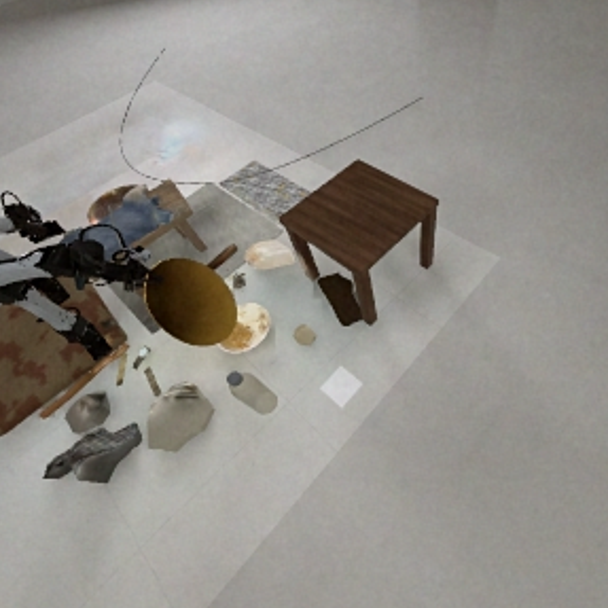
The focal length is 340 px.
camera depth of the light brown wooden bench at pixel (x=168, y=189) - 1.72 metres
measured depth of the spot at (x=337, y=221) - 1.22 metres
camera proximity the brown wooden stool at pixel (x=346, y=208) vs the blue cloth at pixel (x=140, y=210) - the brown wooden stool
